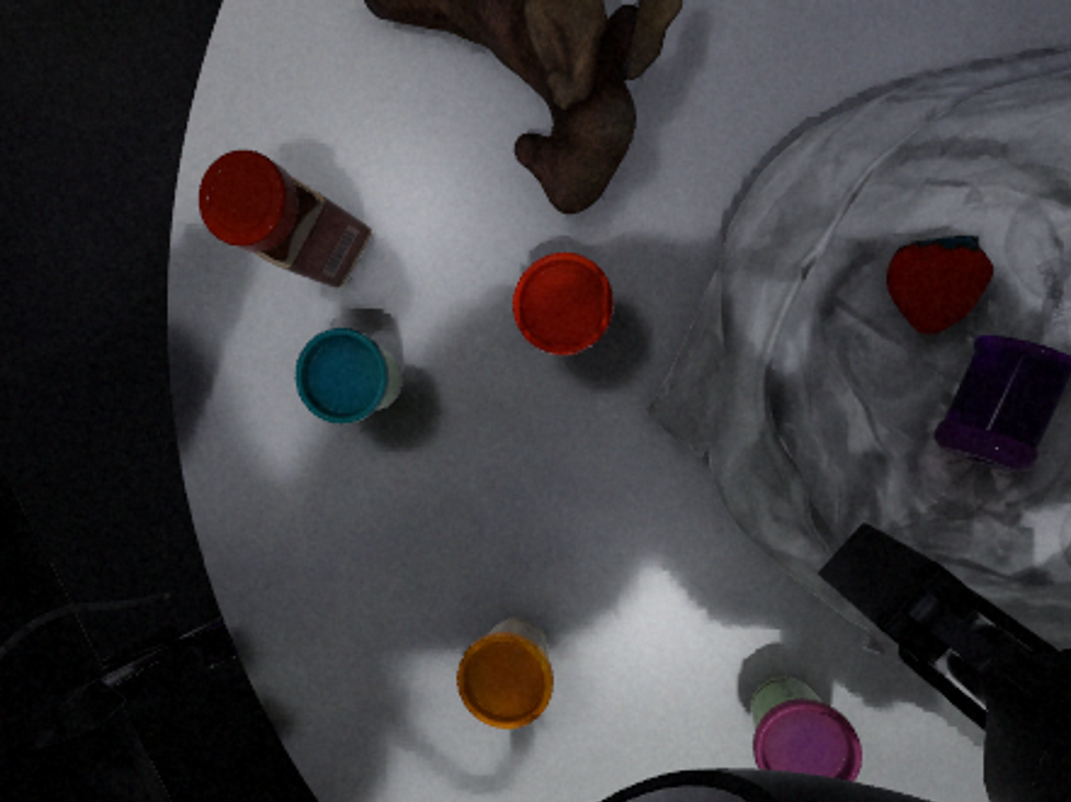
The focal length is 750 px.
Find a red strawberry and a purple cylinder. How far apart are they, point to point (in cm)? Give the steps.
Red strawberry: at (938, 275), depth ≈ 36.0 cm
Purple cylinder: at (1013, 397), depth ≈ 35.7 cm
Offset in the image plane ≈ 6.8 cm
Depth offset = 36.0 - 35.7 = 0.3 cm
Straight-line distance = sqrt(offset in the image plane^2 + depth offset^2) = sqrt(6.8^2 + 0.3^2) = 6.8 cm
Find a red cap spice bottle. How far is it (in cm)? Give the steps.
Location: (324, 234)
Edges: (298, 274), (334, 201)
Size in pixels = sqrt((334 - 298)^2 + (274 - 201)^2) = 81 px
Real size ≈ 4.2 cm
Depth = focal length * real size / size in pixels = 750 * 4.2 / 81 = 38.9 cm
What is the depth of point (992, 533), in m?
0.40
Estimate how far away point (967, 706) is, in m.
0.25
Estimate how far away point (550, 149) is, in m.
0.39
